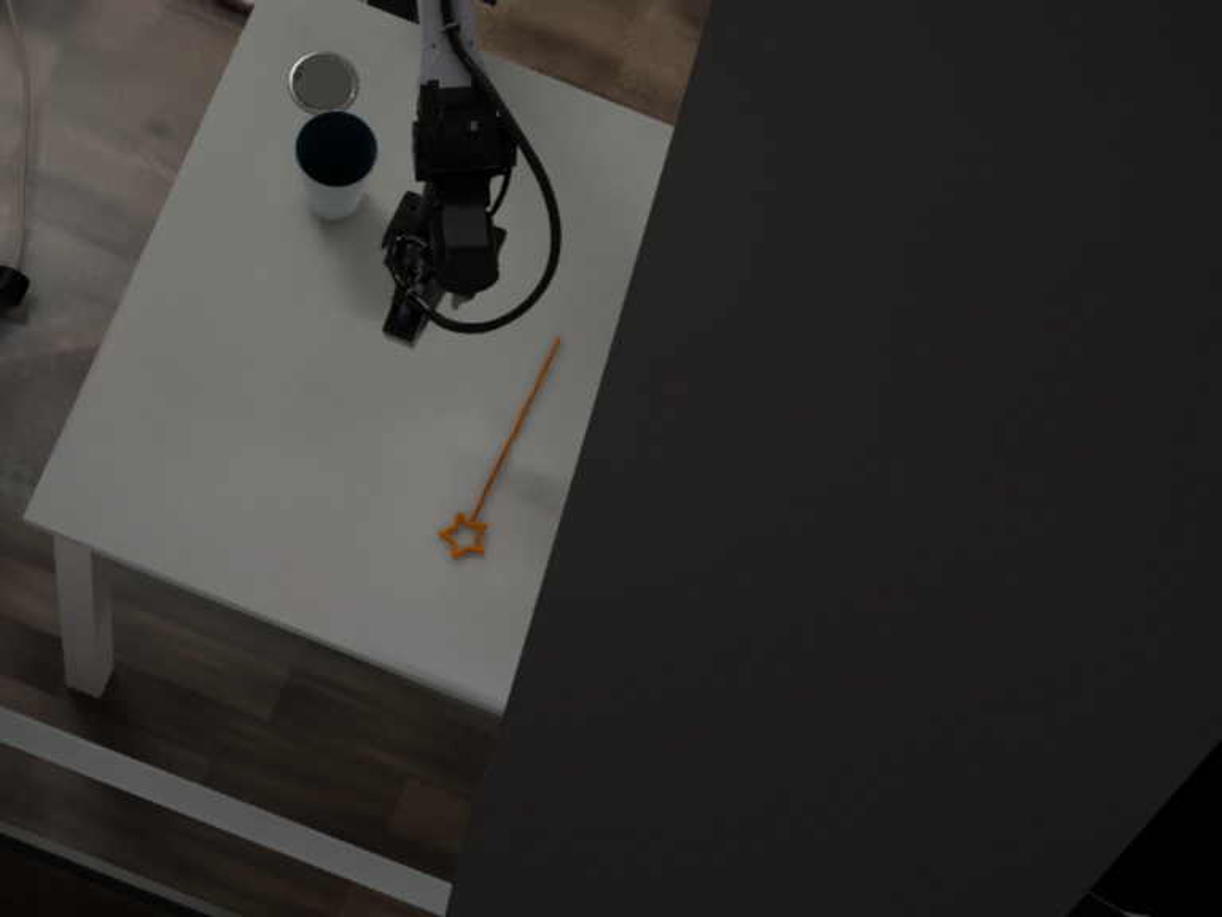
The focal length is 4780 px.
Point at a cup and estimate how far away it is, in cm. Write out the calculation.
Pixel: (346, 148)
Edges: (299, 173), (376, 154)
Span in pixels = sqrt((376 - 299)**2 + (173 - 154)**2) = 79 px
Physical span ~ 7.8 cm
Distance from the camera = focal length * physical span / span in pixels = 4780 * 7.8 / 79 = 471.9 cm
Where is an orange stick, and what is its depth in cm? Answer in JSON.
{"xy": [479, 546], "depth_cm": 451.6}
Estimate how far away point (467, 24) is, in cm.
420.6
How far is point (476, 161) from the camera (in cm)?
419.5
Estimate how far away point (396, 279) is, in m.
4.28
